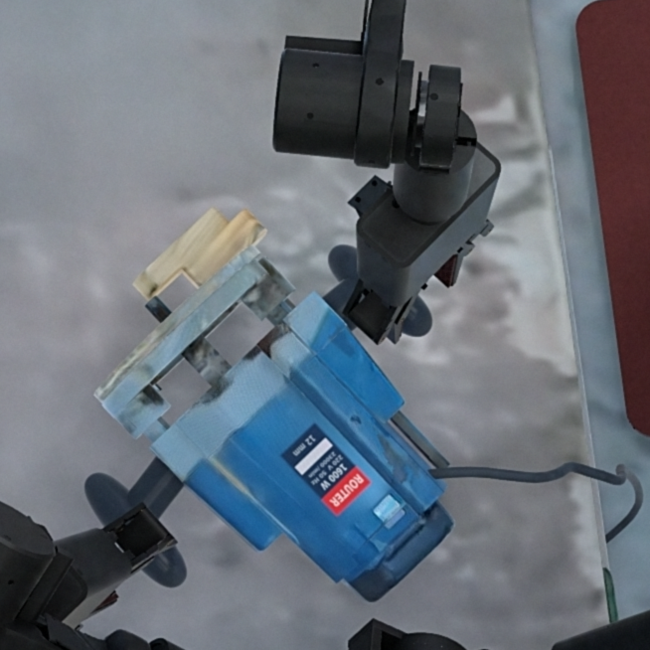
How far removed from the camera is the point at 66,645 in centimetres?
141.7

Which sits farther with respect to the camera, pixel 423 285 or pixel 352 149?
pixel 423 285

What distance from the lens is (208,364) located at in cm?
182.1

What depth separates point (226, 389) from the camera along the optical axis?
1782 millimetres

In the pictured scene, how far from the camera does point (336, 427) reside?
177.9 centimetres

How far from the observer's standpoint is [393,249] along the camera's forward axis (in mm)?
1552

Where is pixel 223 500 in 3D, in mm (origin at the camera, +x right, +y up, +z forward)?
(-74, -127, 1808)

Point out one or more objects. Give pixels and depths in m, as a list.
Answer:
- blue plunge router [354,515]: 1.788 m
- dark grey power cord [612,479]: 1.865 m

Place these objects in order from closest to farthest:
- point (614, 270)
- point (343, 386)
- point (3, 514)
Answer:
point (3, 514), point (343, 386), point (614, 270)

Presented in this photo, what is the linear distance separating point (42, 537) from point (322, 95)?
295mm

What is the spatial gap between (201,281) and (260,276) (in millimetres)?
47

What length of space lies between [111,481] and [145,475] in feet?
0.095

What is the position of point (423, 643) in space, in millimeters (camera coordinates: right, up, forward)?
(62, -201, 1585)

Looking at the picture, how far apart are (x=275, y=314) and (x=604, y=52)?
941 millimetres

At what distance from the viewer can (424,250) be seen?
155.3cm

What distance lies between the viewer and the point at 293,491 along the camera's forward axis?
1.785 meters

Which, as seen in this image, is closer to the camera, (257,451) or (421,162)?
(421,162)

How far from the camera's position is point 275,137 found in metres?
1.410
